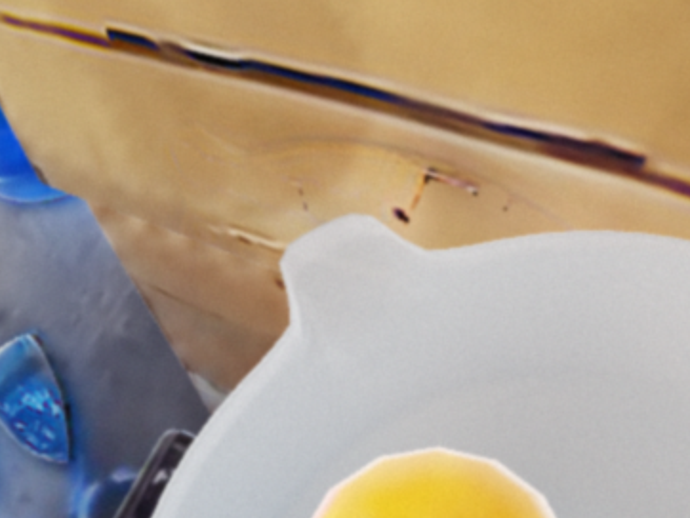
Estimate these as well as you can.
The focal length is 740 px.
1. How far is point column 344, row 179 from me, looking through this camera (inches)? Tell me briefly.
About 7.7 in.
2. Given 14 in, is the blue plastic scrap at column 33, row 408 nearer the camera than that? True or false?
False.
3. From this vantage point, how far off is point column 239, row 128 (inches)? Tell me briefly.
Maybe 7.8 in.
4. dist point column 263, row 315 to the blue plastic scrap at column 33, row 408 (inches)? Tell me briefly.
Estimated: 15.1 in.
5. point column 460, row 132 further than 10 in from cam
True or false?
False.
